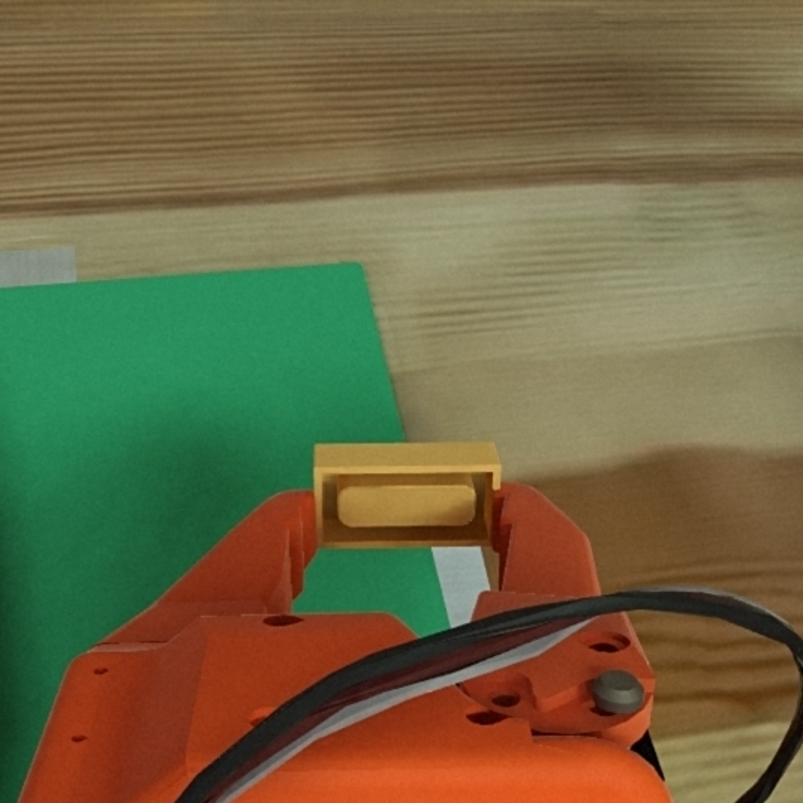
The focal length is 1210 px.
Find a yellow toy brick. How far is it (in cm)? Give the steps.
Position in the image: (435, 514)
Edge pixels: (407, 443), (409, 546)
Span in the image = sqrt((409 - 407)**2 + (546 - 443)**2) = 103 px
True span ~ 1.8 cm
Distance from the camera = focal length * true span / span in the image = 1210 * 1.8 / 103 = 21.1 cm
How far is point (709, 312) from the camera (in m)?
0.38
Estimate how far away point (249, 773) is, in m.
0.09
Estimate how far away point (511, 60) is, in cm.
40.5
